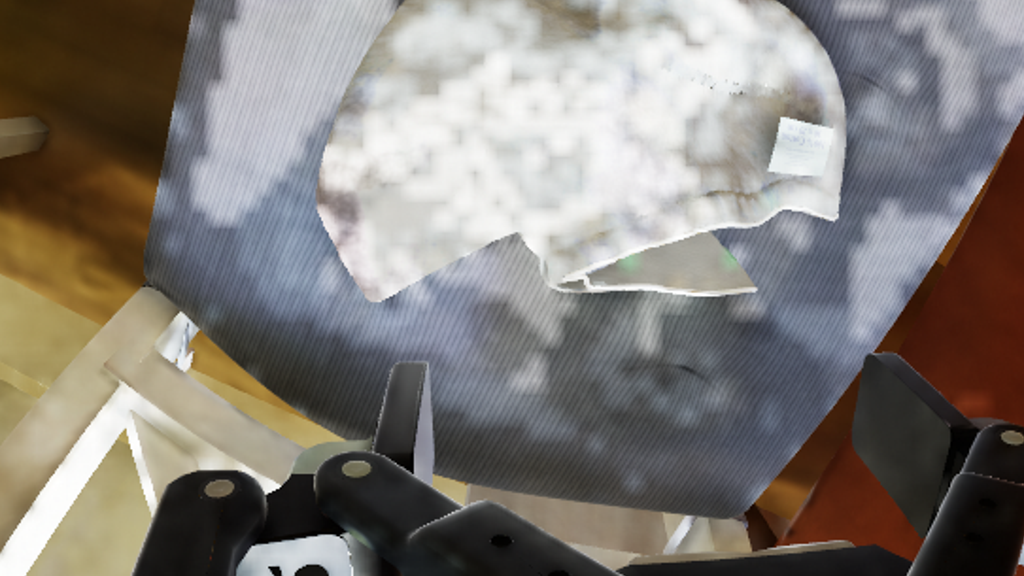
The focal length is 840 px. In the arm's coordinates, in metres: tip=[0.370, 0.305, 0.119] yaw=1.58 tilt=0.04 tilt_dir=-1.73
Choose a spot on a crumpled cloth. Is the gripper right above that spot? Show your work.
Crumpled cloth: at (505, 50)
Where the gripper would land: (589, 233)
Offset right in the picture ≈ -0.029 m
Offset up in the picture ≈ 0.062 m
Picture right, in the arm's axes = (cos(yaw), sin(yaw)) = (cos(1.58), sin(1.58)) = (-0.009, 1.000)
Picture up, in the arm's axes = (-sin(yaw), cos(yaw)) = (-1.000, -0.009)
Move = offset right * picture right + offset up * picture up = -0.029 * (-0.009, 1.000) + 0.062 * (-1.000, -0.009) = (-0.062, -0.030) m
New position = tip + move = (0.370, 0.305) + (-0.062, -0.030) = (0.308, 0.275) m
Length of the move = sqrt((-0.062)^2 + (-0.030)^2) = 0.069 m
Lined up (within 0.02 m)? 0.069 >= 0.02, so no
